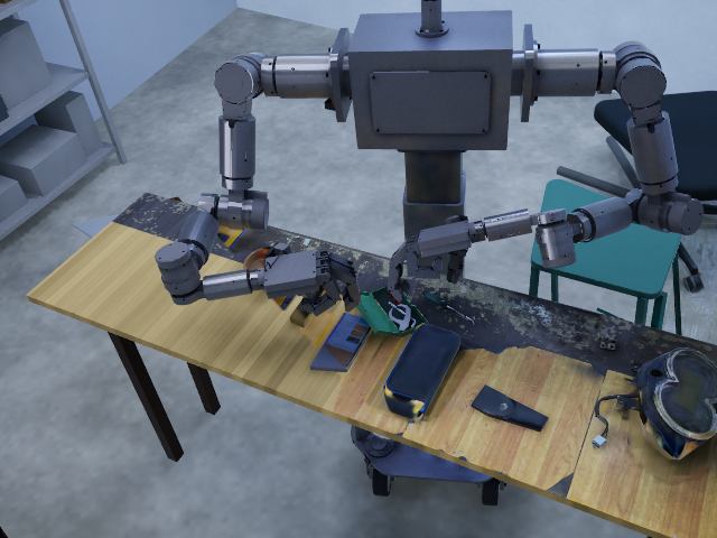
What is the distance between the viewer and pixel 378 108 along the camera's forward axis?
4.787 feet

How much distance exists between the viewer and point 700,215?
1454 millimetres

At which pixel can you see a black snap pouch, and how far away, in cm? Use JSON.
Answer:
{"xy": [493, 402], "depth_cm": 140.8}

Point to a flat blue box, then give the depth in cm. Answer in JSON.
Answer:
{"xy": [337, 344], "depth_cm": 155.5}

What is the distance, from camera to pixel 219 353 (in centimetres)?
158.2

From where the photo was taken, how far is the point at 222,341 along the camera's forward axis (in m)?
1.609

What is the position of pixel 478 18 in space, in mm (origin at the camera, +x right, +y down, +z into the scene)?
(242, -504, 1447)

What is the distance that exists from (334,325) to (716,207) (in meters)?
2.076

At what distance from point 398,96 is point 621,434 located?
0.777m

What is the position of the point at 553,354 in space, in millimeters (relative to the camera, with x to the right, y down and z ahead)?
(407, 178, 1497)

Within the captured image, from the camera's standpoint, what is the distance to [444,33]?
1401 mm

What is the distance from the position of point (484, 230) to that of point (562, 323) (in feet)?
0.964

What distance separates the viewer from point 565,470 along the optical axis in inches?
51.20

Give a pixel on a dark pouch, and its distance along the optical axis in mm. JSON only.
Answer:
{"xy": [429, 371], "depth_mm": 1425}

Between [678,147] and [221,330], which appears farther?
[678,147]

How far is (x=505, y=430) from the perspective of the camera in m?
1.372

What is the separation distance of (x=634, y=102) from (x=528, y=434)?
660 millimetres

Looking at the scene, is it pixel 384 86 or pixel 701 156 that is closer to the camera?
pixel 384 86

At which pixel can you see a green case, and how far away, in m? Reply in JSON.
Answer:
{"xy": [372, 303], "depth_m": 1.639}

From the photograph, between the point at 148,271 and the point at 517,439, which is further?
the point at 148,271

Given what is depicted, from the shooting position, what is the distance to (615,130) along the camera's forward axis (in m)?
2.861
